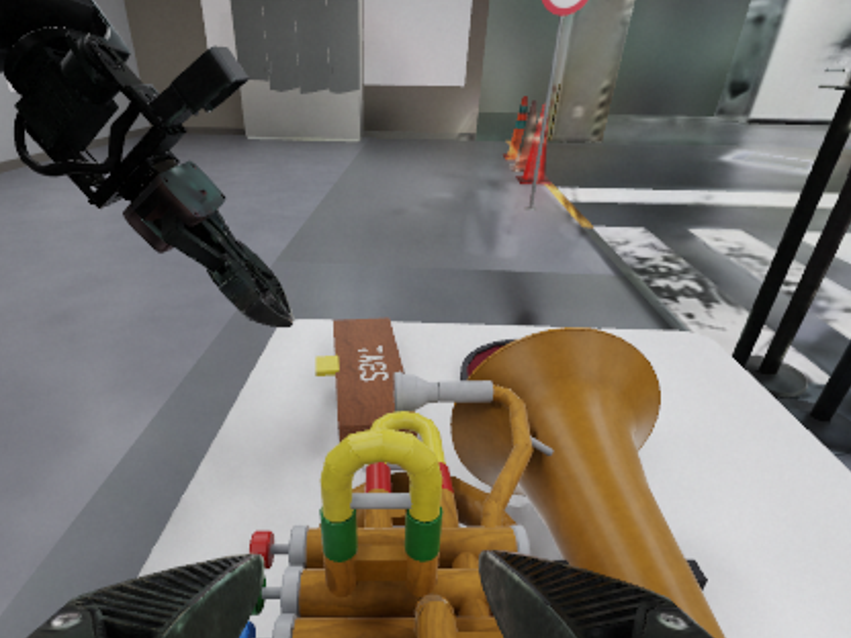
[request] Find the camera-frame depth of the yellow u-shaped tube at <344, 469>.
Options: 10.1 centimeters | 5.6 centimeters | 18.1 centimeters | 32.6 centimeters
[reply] 18.1 centimeters
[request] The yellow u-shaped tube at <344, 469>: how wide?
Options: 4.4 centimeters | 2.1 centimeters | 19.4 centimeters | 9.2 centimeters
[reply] 4.4 centimeters
